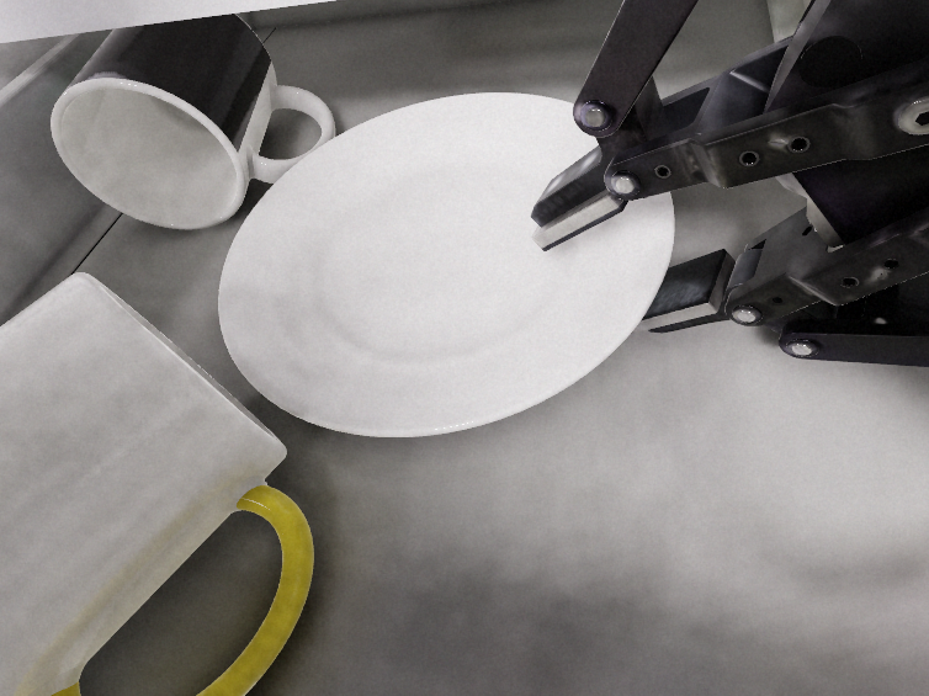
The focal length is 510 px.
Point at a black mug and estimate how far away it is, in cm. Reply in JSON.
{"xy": [206, 109], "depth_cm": 22.6}
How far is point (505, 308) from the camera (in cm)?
19.6
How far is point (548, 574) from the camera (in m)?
0.145
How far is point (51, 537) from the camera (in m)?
0.114
